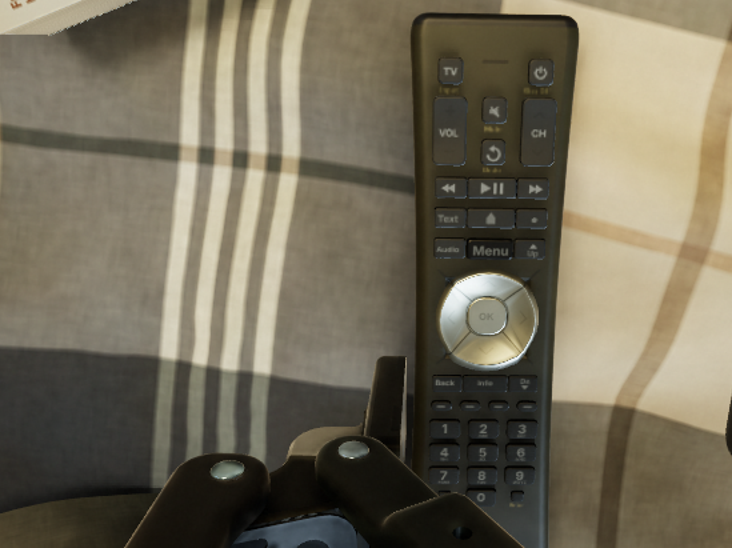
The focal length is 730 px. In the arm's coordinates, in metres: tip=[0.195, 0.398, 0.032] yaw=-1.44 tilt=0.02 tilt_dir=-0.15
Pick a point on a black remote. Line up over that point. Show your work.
Black remote: pixel (500, 400)
Where the gripper would land: (526, 288)
Offset right in the image ≈ -0.006 m
Offset up in the image ≈ -0.041 m
Image right, in the arm's axes = (cos(yaw), sin(yaw)) = (cos(-1.44), sin(-1.44)) = (0.130, -0.991)
Image up, in the arm's axes = (-sin(yaw), cos(yaw)) = (0.991, 0.130)
Move = offset right * image right + offset up * image up = -0.006 * (0.130, -0.991) + (-0.041) * (0.991, 0.130) = (-0.041, 0.001) m
New position = tip + move = (0.195, 0.398) + (-0.041, 0.001) = (0.154, 0.399) m
Distance to move = sqrt((-0.041)^2 + 0.001^2) = 0.041 m
Lined up to begin with (within 0.02 m)? 0.041 >= 0.02, so no
